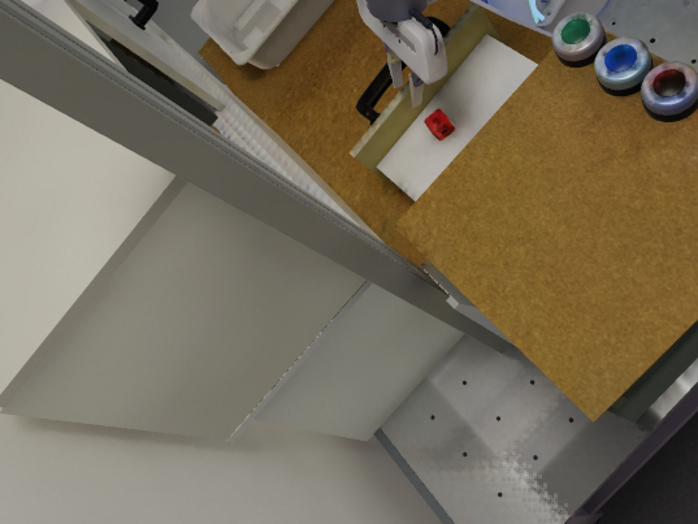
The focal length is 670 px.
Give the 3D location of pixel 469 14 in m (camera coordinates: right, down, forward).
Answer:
(0.205, -0.419, 1.124)

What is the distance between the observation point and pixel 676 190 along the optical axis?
816 millimetres

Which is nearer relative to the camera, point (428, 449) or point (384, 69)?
point (384, 69)

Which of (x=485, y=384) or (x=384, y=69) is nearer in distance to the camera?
(x=384, y=69)

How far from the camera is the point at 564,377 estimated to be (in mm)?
819

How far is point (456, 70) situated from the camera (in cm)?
118.3

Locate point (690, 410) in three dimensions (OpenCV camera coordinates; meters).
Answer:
(0.843, 0.365, 1.635)

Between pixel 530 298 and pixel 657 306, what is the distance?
0.502ft

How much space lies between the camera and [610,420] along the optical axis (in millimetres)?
1169

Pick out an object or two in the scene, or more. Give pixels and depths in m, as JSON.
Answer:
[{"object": "dark red button lens", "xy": [672, 81], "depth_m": 0.819}, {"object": "blue button lens", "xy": [618, 59], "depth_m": 0.865}, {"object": "red block", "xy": [441, 125], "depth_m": 1.125}]

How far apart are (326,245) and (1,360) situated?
0.377 meters

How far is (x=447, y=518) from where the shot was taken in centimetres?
126.8

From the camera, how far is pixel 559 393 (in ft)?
4.028

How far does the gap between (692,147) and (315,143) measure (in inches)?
32.19

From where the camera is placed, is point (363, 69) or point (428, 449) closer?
point (428, 449)

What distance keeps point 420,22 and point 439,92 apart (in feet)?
0.909

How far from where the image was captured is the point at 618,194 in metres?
0.853

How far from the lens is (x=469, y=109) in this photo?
1.145m
